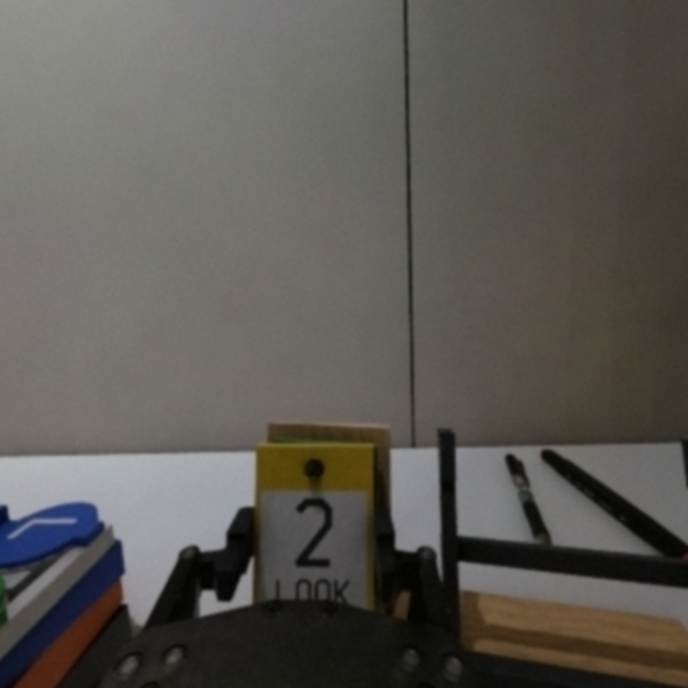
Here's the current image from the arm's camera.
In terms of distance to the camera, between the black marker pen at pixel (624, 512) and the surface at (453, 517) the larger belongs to the black marker pen at pixel (624, 512).
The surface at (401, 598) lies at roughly 19.6 centimetres from the camera.
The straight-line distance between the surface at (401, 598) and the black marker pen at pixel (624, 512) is 19.4 centimetres.
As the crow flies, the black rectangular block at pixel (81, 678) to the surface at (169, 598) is 11.9 centimetres.
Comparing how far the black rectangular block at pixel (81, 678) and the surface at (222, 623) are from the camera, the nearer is the surface at (222, 623).
